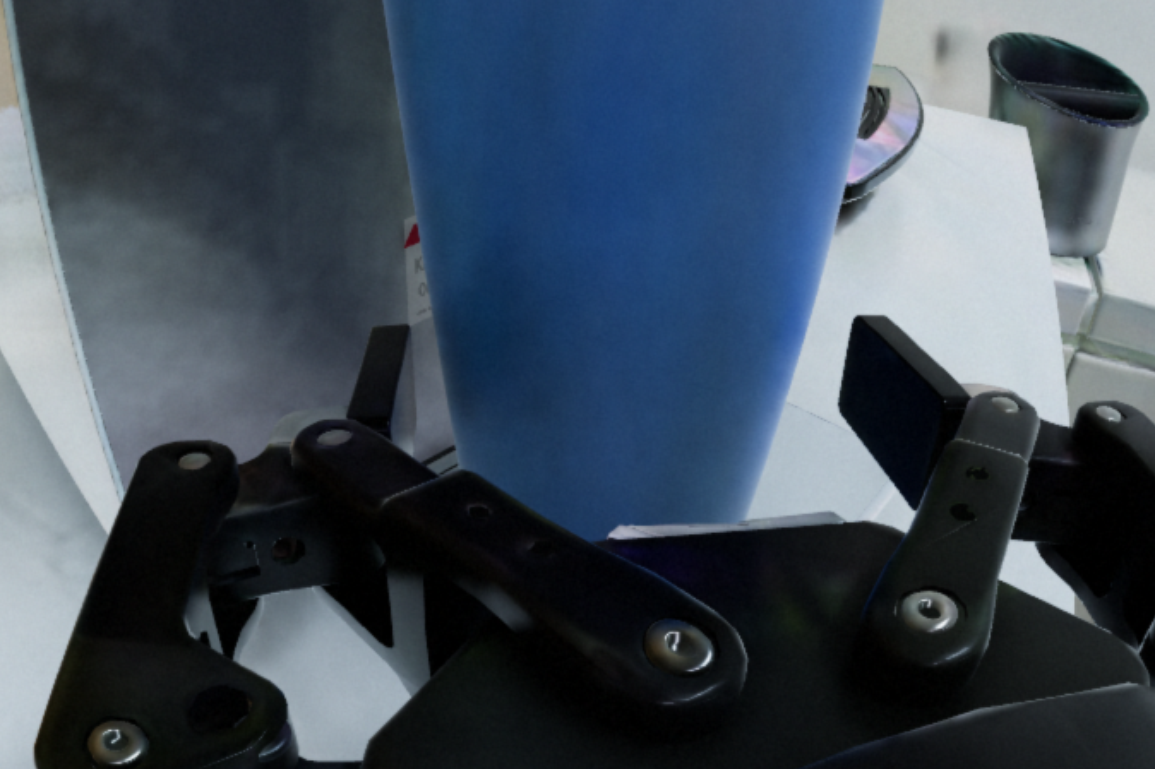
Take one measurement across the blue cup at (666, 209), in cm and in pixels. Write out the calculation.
Actual span ≈ 6.8 cm
Opposite edges: (414, 209), (839, 209)
Apparent span = 839 - 414 = 425 px
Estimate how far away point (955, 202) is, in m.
0.445
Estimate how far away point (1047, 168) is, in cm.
63.0
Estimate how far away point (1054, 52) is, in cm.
70.1
